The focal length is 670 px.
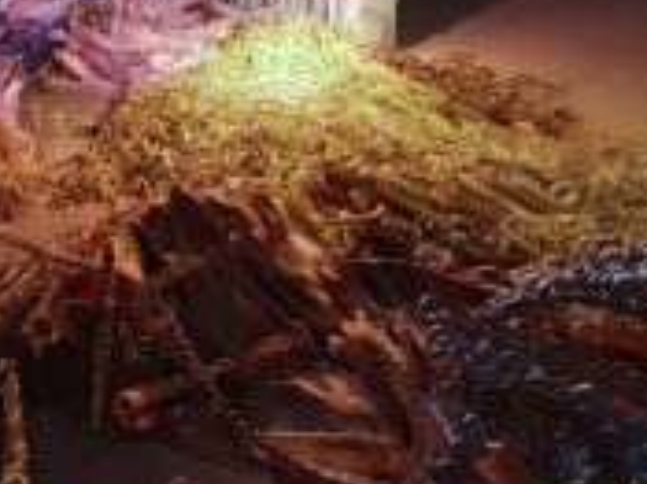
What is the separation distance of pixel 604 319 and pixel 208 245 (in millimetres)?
283

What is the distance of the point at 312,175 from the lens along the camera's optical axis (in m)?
0.637

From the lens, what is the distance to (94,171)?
0.745m

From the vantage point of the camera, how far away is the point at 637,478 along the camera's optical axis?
9.15 inches

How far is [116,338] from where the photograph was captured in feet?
1.688

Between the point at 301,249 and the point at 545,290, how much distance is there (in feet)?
0.846

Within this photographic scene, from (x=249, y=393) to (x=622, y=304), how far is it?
245mm

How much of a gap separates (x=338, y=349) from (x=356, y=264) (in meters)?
0.079

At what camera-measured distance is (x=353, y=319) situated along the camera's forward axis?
527 millimetres

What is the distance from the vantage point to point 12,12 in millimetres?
1225

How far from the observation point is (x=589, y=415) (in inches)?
10.12

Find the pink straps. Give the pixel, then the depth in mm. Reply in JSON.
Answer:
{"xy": [134, 64], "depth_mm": 1017}

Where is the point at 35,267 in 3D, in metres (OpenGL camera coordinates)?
(-0.270, -0.022, -0.589)

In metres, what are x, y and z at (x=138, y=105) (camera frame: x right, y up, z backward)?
(-0.244, 0.180, -0.866)

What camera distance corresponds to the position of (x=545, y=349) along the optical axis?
31.2cm
